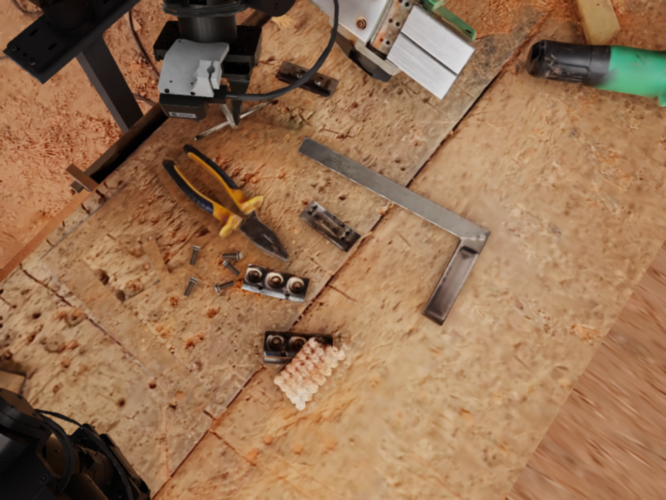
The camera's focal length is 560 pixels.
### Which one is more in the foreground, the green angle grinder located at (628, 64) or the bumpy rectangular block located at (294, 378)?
The bumpy rectangular block

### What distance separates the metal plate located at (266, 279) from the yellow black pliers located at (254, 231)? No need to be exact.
7 cm

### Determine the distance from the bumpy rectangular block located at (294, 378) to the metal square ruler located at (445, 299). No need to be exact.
22 cm

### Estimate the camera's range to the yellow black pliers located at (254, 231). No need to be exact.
75 cm

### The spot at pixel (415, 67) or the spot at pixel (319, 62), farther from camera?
The spot at pixel (415, 67)

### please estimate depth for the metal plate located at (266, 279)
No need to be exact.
73 cm

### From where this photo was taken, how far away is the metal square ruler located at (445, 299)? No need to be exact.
73 cm

